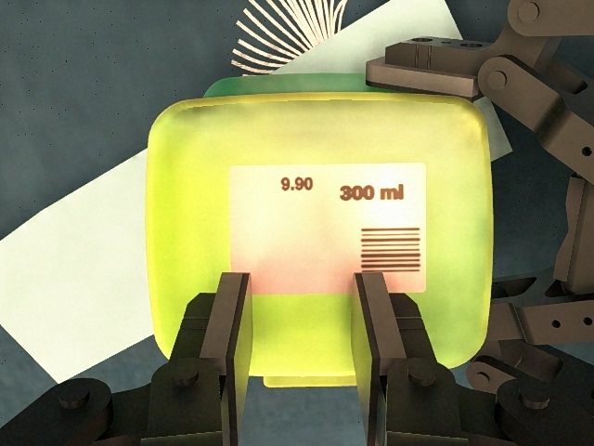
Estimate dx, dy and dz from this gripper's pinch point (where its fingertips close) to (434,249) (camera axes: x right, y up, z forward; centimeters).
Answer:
(3.3, 1.6, 1.0)

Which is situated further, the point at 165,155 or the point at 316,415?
the point at 316,415

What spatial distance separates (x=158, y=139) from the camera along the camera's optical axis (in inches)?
6.69

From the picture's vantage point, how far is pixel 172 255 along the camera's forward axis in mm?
171

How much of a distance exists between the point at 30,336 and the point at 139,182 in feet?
0.280

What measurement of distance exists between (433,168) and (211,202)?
0.056 metres

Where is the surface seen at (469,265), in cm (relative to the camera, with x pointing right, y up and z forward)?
(4.3, -1.1, 17.1)

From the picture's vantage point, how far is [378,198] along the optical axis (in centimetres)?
16.9

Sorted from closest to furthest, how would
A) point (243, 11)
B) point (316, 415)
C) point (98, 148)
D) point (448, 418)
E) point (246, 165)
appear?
point (448, 418)
point (246, 165)
point (243, 11)
point (98, 148)
point (316, 415)

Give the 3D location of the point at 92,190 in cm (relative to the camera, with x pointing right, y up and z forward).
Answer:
(-7.6, 1.2, 25.2)

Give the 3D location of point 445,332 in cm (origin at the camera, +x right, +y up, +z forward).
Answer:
(3.8, -2.8, 17.2)

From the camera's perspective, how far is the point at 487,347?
220mm

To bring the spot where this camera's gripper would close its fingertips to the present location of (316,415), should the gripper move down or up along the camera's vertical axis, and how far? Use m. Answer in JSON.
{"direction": "down", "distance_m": 0.062}

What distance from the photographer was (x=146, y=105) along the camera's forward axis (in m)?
0.241

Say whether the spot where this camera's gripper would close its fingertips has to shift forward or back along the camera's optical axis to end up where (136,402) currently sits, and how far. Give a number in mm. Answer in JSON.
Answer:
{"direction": "back", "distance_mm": 38}

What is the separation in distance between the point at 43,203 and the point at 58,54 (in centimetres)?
5.8

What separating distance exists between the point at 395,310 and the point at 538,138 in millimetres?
64

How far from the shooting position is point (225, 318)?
14.1cm

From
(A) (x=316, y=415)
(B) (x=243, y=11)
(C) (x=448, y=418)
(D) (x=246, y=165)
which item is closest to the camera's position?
(C) (x=448, y=418)

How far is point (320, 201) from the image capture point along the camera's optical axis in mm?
169

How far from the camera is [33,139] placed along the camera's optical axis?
0.246 m

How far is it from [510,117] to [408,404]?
15.7cm

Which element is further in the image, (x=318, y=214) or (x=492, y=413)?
(x=318, y=214)

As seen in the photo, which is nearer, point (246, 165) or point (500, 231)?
point (246, 165)

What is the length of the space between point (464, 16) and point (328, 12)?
4.6 centimetres

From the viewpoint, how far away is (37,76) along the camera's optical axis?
237 mm

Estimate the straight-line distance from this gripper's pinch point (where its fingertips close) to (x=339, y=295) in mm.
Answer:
15
